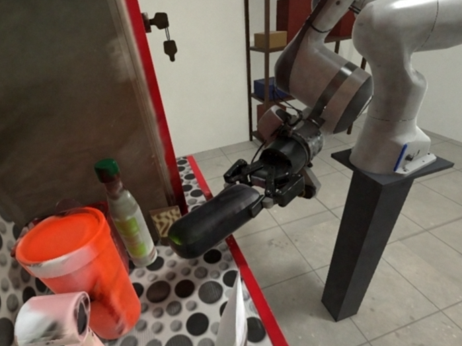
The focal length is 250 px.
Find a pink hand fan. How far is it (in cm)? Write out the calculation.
Position in the image: (59, 325)
Edge pixels: (14, 336), (90, 328)
Apparent size = sqrt((90 - 14)**2 + (336 - 328)**2) = 76 px
Physical size ~ 8.1 cm
Distance = focal length * physical size / apparent size = 250 * 8.1 / 76 = 26.6 cm
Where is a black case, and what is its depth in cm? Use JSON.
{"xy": [207, 228], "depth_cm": 34.6}
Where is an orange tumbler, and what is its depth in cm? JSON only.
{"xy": [78, 235], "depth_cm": 30.2}
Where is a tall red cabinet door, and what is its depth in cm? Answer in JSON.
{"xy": [168, 49], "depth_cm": 39.2}
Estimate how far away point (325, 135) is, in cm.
47.7
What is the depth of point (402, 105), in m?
0.570
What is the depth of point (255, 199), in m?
0.389
